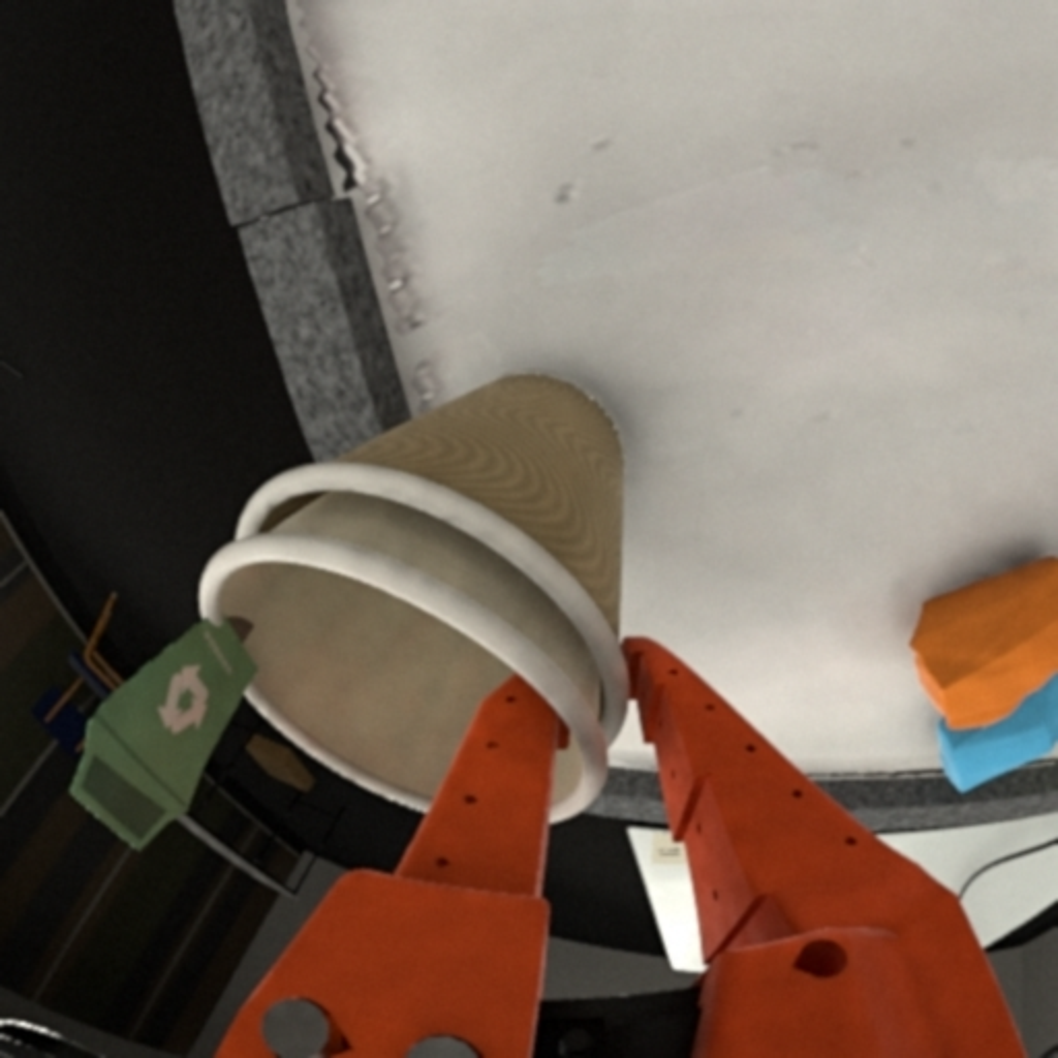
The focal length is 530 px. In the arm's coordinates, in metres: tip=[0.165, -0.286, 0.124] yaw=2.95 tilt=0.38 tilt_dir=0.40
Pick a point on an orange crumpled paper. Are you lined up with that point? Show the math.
Orange crumpled paper: at (1015, 618)
Going straight down, the gripper lands at: (602, 483)
Gap right in the image ≈ 0.133 m
Gap up in the image ≈ -0.009 m
Image right, in the arm's axes = (cos(yaw), sin(yaw)) = (cos(2.95), sin(2.95)) = (-0.982, 0.190)
Image up, in the arm's axes = (-sin(yaw), cos(yaw)) = (-0.190, -0.982)
Move = gap right * image right + gap up * image up = 0.133 * (-0.982, 0.190) + (-0.009) * (-0.190, -0.982) = (-0.129, 0.034) m
New position = tip + move = (0.165, -0.286) + (-0.129, 0.034) = (0.036, -0.252) m
Length of the move = sqrt((-0.129)^2 + 0.034^2) = 0.133 m
Lined up (within 0.02 m)? 0.133 >= 0.02, so no
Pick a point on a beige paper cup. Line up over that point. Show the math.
Beige paper cup: at (544, 432)
Going straight down, the gripper lands at: (602, 483)
Gap right in the image ≈ -0.008 m
Gap up in the image ≈ 0.028 m
Image right, in the arm's axes = (cos(yaw), sin(yaw)) = (cos(2.95), sin(2.95)) = (-0.982, 0.190)
Image up, in the arm's axes = (-sin(yaw), cos(yaw)) = (-0.190, -0.982)
Move = gap right * image right + gap up * image up = -0.008 * (-0.982, 0.190) + 0.028 * (-0.190, -0.982) = (0.003, -0.029) m
New position = tip + move = (0.165, -0.286) + (0.003, -0.029) = (0.168, -0.315) m
Length of the move = sqrt(0.003^2 + (-0.029)^2) = 0.029 m
Lined up to begin with (within 0.02 m)? 0.029 >= 0.02, so no
